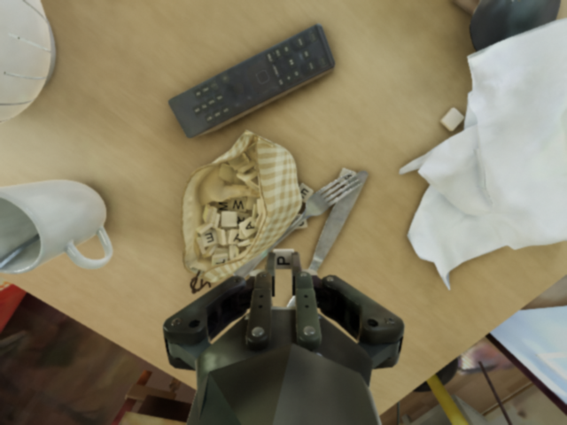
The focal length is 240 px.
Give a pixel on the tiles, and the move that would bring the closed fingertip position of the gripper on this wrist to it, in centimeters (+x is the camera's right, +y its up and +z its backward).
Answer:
(247, 226), offset (-4.4, 2.9, -7.0)

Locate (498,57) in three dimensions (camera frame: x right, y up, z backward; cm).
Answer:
(18.1, 13.0, -20.1)

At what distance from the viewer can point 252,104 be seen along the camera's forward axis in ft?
0.837

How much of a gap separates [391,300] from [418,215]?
134mm

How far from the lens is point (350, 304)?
0.148m

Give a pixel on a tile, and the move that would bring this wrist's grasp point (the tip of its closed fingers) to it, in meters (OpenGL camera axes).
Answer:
(282, 261), offset (-0.001, 0.001, 0.005)

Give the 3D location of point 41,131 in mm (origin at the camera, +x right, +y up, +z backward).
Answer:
(-292, 98, -286)

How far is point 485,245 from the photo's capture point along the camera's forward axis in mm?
307

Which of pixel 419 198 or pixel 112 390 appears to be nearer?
pixel 419 198

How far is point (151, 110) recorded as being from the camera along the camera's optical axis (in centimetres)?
27.9

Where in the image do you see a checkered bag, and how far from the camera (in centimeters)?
(278, 197), 25.8 centimeters

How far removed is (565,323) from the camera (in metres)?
1.104

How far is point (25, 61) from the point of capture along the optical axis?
0.198m

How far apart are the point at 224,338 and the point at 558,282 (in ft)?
5.892

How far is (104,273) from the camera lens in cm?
34.0

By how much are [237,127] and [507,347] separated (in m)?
1.434

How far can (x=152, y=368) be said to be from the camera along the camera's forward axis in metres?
1.400

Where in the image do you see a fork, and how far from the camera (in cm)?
(311, 209), 30.6 cm

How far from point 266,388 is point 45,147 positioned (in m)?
0.385

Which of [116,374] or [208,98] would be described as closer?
[208,98]

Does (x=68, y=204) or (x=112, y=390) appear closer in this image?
(x=68, y=204)
